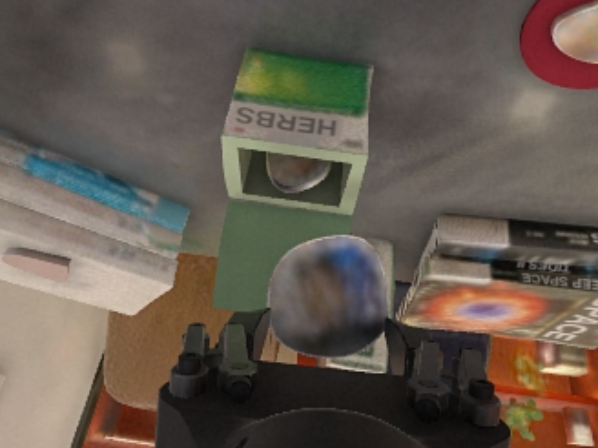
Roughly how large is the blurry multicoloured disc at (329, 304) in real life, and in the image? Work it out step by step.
Physical span: about 6.2 cm
Endpoints: (329, 236), (329, 358)
Span in pixels = 358 - 236 = 122 px
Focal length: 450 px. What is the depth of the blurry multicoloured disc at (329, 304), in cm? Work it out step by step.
Depth = focal length * physical span / span in pixels = 450 * 6.2 / 122 = 22.9 cm
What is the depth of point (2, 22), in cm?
29.5
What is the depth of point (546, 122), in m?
0.312
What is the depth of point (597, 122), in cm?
30.6
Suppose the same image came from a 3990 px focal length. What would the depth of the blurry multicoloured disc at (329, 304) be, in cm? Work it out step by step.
Depth = focal length * physical span / span in pixels = 3990 * 6.2 / 122 = 202.8 cm
